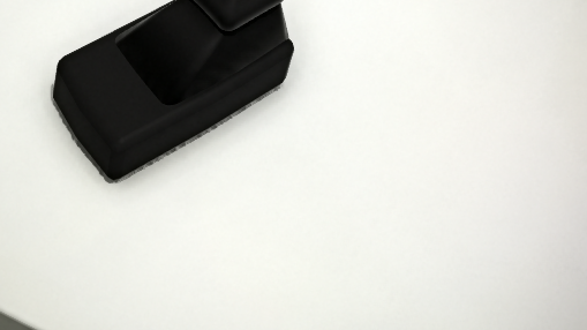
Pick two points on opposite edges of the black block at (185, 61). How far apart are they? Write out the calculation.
Real size: about 6.2 cm
Edge pixels: (154, 10), (221, 119)
Size in the image = sqrt((221 - 154)^2 + (119 - 10)^2) = 128 px
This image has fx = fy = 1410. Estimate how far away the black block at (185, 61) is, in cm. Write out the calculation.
Distance = focal length * real size / size in the image = 1410 * 6.2 / 128 = 68.3 cm
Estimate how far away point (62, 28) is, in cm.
71.9
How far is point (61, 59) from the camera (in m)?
0.67
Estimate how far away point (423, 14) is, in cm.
73.6
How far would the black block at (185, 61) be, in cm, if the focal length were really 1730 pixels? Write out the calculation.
Distance = focal length * real size / size in the image = 1730 * 6.2 / 128 = 83.8 cm
